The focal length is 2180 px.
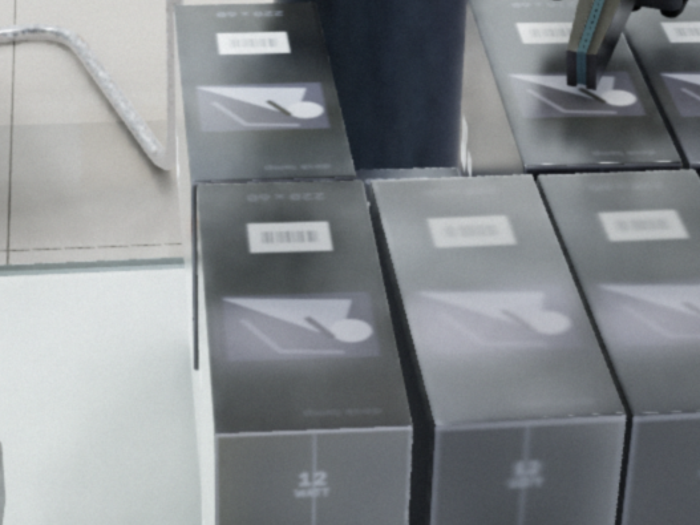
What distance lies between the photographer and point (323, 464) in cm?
81.3

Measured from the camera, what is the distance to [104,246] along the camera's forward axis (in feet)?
9.257

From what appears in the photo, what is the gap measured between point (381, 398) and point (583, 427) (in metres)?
0.077

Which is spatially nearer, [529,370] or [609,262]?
[529,370]

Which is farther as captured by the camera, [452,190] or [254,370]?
[452,190]

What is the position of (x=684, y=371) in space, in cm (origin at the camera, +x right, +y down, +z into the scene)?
(13.0, 4.2, 84.2)

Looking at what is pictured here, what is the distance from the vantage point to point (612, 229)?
0.933 metres

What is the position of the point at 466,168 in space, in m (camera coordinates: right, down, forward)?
(0.062, -0.050, 1.157)

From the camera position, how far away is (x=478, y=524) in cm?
83.5

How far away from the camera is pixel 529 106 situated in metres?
1.030

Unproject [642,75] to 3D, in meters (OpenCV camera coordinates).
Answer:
(0.144, -0.093, 1.071)

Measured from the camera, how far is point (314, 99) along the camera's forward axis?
40.60 inches

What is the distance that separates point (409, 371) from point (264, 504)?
0.086 m

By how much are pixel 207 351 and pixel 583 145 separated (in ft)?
0.773

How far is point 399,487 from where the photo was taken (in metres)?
0.822

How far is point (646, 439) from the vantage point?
822mm

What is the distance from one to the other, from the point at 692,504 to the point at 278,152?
0.859 feet

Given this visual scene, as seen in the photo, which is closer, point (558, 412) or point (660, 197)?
point (558, 412)

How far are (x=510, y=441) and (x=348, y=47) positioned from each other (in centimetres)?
89.0

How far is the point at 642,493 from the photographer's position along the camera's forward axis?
83.6cm

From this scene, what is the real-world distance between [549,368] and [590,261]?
3.31 inches
